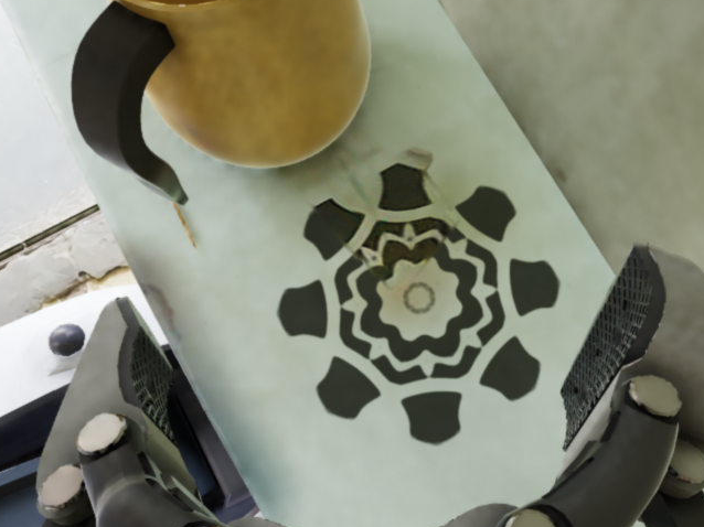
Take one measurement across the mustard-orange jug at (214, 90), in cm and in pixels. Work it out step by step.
Actual span ≈ 13.6 cm
Edge pixels: (70, 90), (366, 90)
Span in the image = 366 - 70 = 296 px
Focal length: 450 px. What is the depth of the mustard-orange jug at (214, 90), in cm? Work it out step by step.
Depth = focal length × actual span / span in the image = 450 × 13.6 / 296 = 20.7 cm
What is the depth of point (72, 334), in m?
0.633
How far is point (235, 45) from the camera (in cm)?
18.4
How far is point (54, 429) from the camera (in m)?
0.088
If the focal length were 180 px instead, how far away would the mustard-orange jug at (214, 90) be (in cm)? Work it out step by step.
Depth = focal length × actual span / span in the image = 180 × 13.6 / 296 = 8.3 cm
